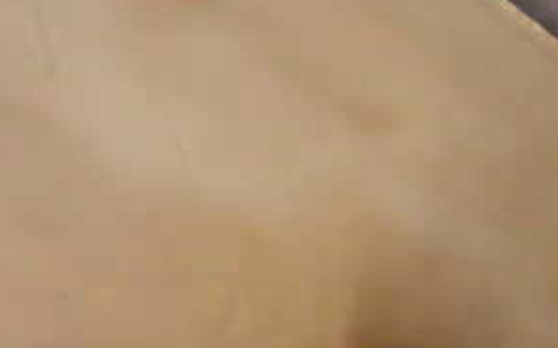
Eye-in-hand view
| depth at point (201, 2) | 11 centimetres. |
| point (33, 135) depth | 12 centimetres. |
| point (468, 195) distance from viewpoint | 12 centimetres. |
